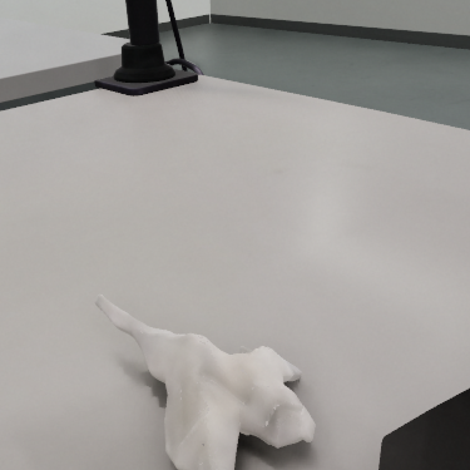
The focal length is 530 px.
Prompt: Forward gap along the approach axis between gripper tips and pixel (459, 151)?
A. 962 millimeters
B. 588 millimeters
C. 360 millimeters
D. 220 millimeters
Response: D. 220 millimeters

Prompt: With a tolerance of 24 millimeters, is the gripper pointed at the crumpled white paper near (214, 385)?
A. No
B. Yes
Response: B. Yes

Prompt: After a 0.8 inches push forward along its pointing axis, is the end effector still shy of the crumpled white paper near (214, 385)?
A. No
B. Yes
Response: B. Yes

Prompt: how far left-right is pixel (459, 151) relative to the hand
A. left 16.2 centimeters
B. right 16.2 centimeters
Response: B. right 16.2 centimeters

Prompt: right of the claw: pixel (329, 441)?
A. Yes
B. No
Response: A. Yes

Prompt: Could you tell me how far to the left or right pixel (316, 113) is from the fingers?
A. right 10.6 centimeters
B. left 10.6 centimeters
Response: A. right 10.6 centimeters

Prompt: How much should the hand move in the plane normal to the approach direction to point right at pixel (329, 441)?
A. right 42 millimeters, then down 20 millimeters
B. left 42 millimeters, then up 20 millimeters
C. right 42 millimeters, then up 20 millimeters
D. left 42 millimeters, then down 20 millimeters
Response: A. right 42 millimeters, then down 20 millimeters

